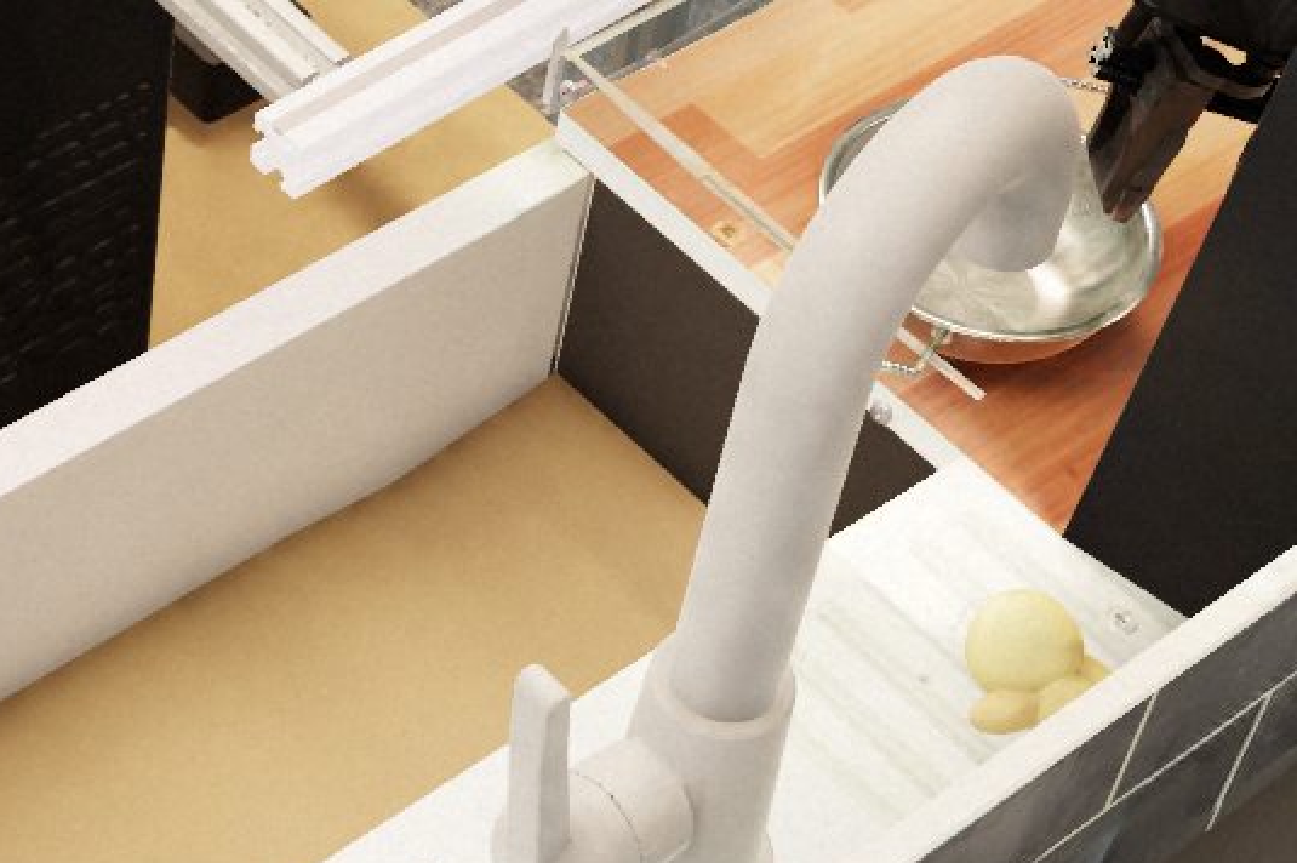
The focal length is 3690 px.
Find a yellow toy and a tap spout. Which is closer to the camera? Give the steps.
Yellow toy: at (1029, 687), depth ≈ 92.9 cm
Tap spout: at (992, 151), depth ≈ 74.3 cm
Depths: 74.3 < 92.9
Closer to the camera: tap spout
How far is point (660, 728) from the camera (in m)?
0.838
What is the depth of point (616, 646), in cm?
107.0
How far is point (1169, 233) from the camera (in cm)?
106.1
